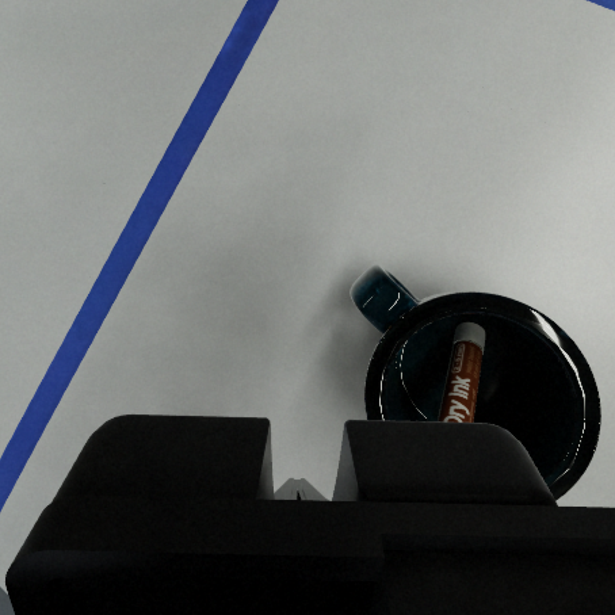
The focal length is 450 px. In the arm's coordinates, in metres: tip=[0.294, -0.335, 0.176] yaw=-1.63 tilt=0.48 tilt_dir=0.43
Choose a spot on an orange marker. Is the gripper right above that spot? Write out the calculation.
Orange marker: pixel (462, 388)
Where the gripper would land: (354, 373)
Error right in the image ~ 0.064 m
Error up in the image ~ 0.012 m, ignoring height (the point only appears below the landing spot because of the viewpoint)
Image right, in the arm's axes = (cos(yaw), sin(yaw)) = (cos(-1.63), sin(-1.63)) = (-0.059, -0.998)
Image up, in the arm's axes = (-sin(yaw), cos(yaw)) = (0.998, -0.059)
Move = error right * image right + error up * image up = 0.064 * (-0.059, -0.998) + 0.012 * (0.998, -0.059) = (0.008, -0.065) m
Goal = tip + move = (0.294, -0.335) + (0.008, -0.065) = (0.302, -0.400) m
Distance to move = sqrt(0.008**2 + (-0.065)**2) = 0.065 m
Lined up (within 0.02 m)? 0.065 >= 0.02, so no
